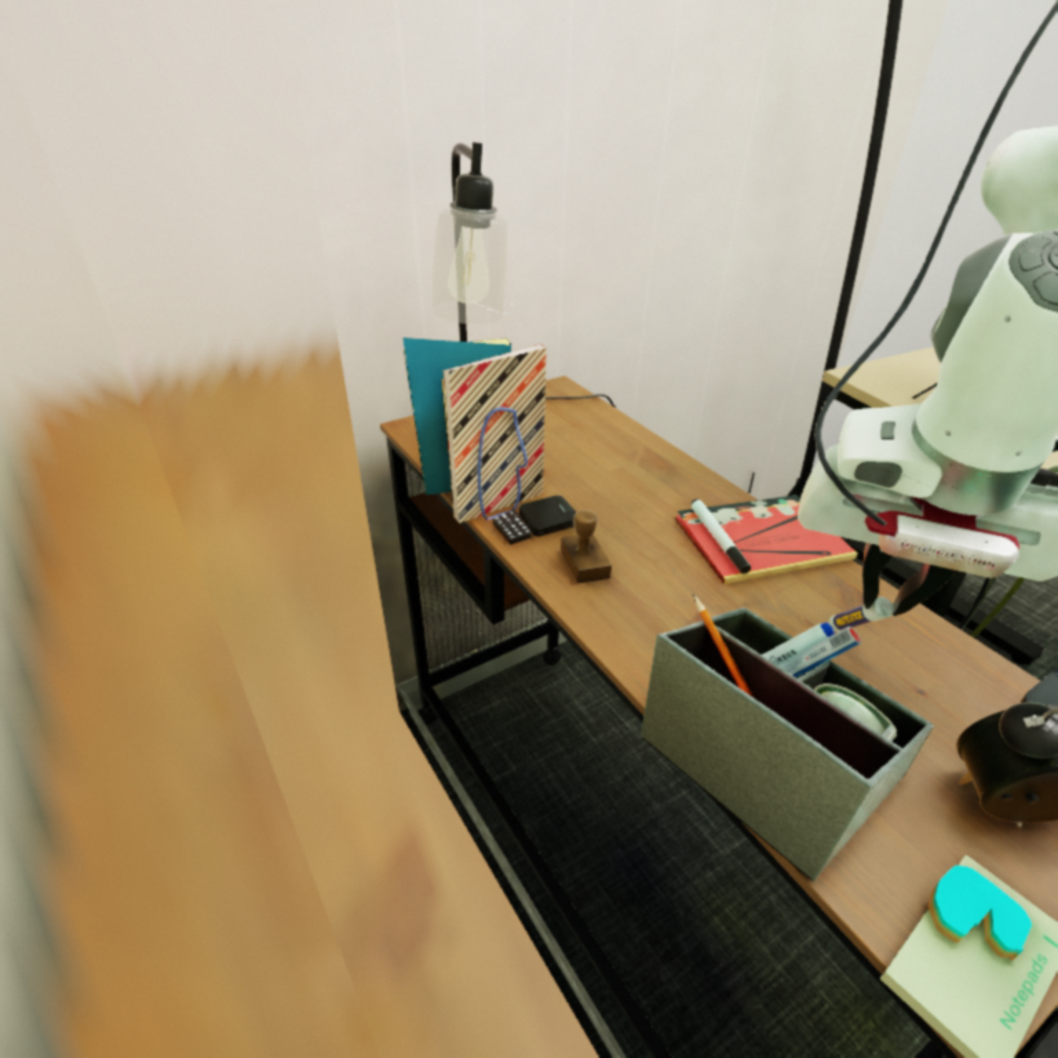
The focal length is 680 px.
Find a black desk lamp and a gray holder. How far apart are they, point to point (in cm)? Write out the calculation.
Black desk lamp: pixel (477, 278), depth ~ 83.1 cm
Gray holder: pixel (805, 777), depth ~ 48.1 cm
Difference across the image ~ 54.6 cm
Depth difference = 83.1 - 48.1 = 35.0 cm
Total distance = sqrt(difference across the image**2 + depth difference**2) = sqrt(54.6**2 + 35.0**2) = 64.9 cm
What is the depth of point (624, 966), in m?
1.145
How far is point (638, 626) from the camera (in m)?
0.736
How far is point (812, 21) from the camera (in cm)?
118.3
